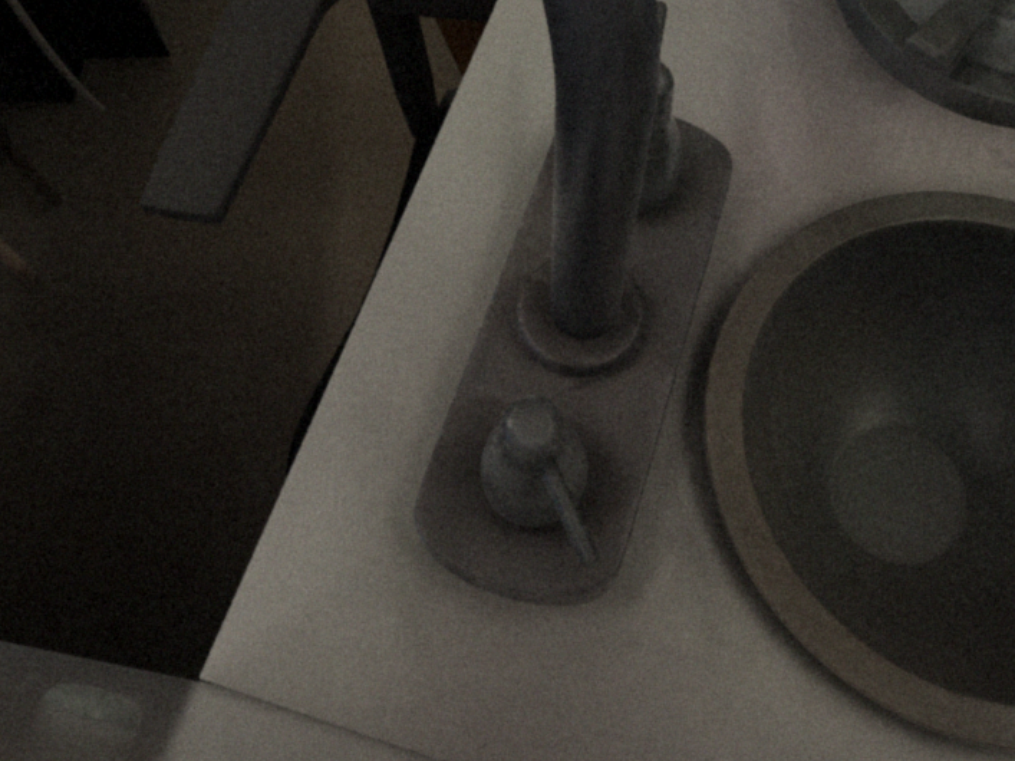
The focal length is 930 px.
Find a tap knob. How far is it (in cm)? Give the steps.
Pixel: (543, 487)
Endpoints: (484, 492), (586, 478)
Size in the image = sqrt((586 - 484)^2 + (492 - 478)^2) = 103 px
Actual size: about 2.6 cm
Distance from the camera = focal length * actual size / size in the image = 930 * 2.6 / 103 = 23.5 cm
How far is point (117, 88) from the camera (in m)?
1.415
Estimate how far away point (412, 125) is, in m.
0.878
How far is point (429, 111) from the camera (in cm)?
85.6
